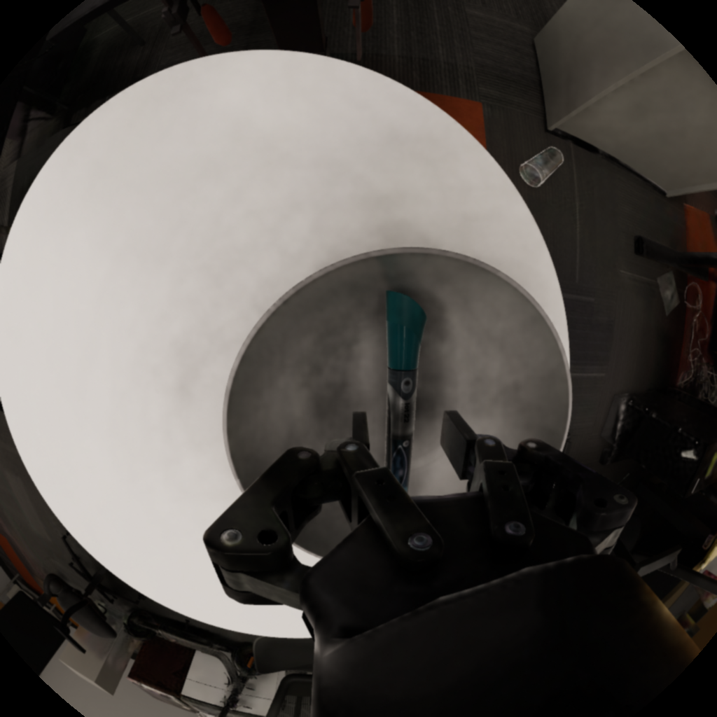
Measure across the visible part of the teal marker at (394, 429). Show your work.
Actual span ≈ 1.6 cm
Edges: (385, 429), (413, 430)
Apparent span = √((413 - 385)² + (430 - 429)²) = 28 px
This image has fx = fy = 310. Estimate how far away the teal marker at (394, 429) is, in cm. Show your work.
Depth = focal length × actual span / apparent span = 310 × 1.6 / 28 = 17.7 cm
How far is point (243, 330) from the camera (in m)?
0.186
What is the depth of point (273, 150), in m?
0.160
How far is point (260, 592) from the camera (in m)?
0.065
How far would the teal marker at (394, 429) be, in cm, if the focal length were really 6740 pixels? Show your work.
Depth = focal length × actual span / apparent span = 6740 × 1.6 / 28 = 385.1 cm
